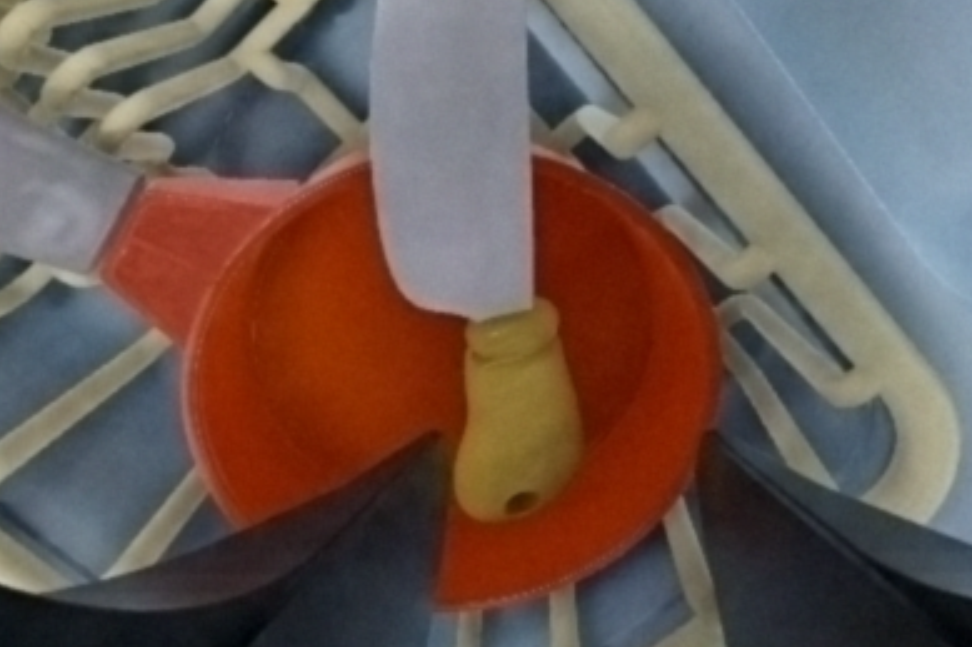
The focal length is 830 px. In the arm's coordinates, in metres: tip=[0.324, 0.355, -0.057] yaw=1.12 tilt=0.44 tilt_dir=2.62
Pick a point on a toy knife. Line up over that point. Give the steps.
Toy knife: pixel (471, 248)
Going straight down, the gripper lands at: (568, 399)
Gap right in the picture ≈ -0.016 m
Gap up in the picture ≈ 0.032 m
Picture right, in the arm's axes = (cos(yaw), sin(yaw)) = (cos(1.12), sin(1.12)) = (0.436, 0.900)
Picture up, in the arm's axes = (-sin(yaw), cos(yaw)) = (-0.900, 0.436)
Move = gap right · picture right + gap up · picture up = -0.016 · (0.436, 0.900) + 0.032 · (-0.900, 0.436) = (-0.036, 0.000) m
Target = tip + move = (0.324, 0.355) + (-0.036, 0.000) = (0.288, 0.355) m
Distance to move = √((-0.036)² + 0.000²) = 0.036 m
Already lined up (within 0.02 m)? 0.036 ≥ 0.02, so no
